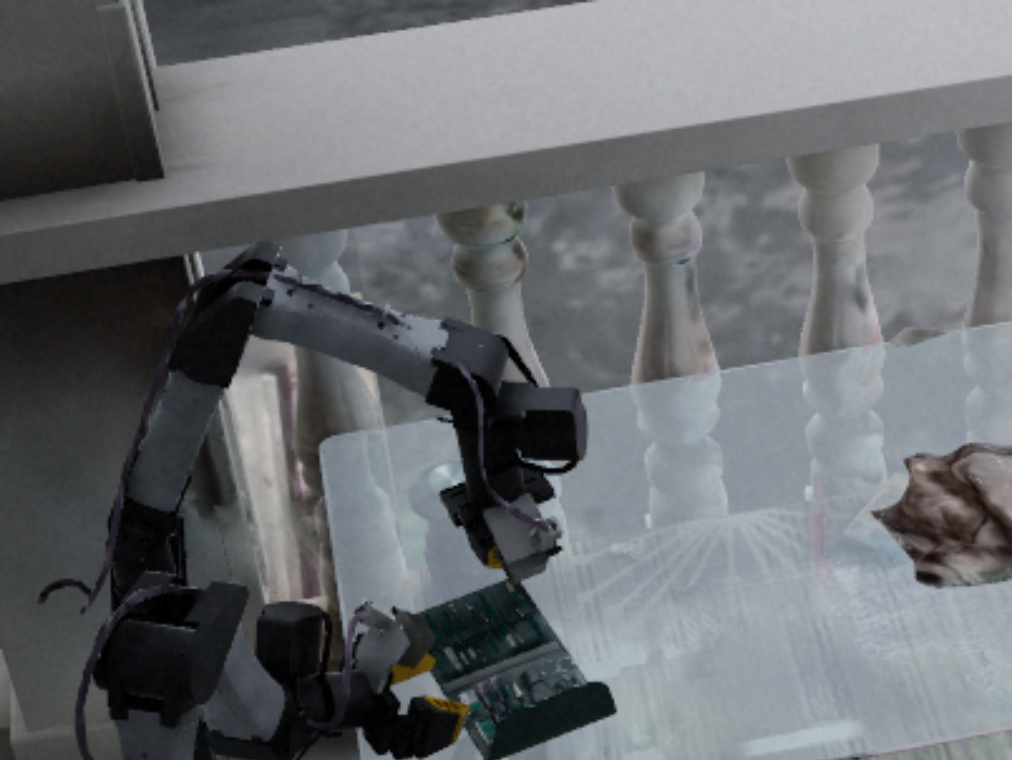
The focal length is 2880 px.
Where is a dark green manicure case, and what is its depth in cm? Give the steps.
Location: (552, 700)
Endpoints: (443, 693), (563, 644)
Size in the image = √((563 − 443)² + (693 − 644)²) = 130 px
Real size ≈ 13.3 cm
Depth = focal length × real size / size in the image = 2880 × 13.3 / 130 = 294.6 cm
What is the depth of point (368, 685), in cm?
277.7
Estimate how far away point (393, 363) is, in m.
2.770
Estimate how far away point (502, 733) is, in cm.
278.6
